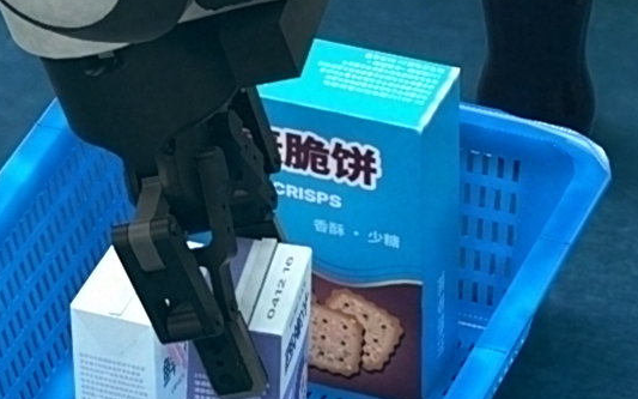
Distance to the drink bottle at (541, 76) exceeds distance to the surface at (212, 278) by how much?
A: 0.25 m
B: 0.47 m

B

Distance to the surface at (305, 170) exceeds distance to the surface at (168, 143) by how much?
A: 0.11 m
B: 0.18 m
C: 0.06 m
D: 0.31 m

D

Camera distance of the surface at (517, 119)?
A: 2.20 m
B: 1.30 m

A

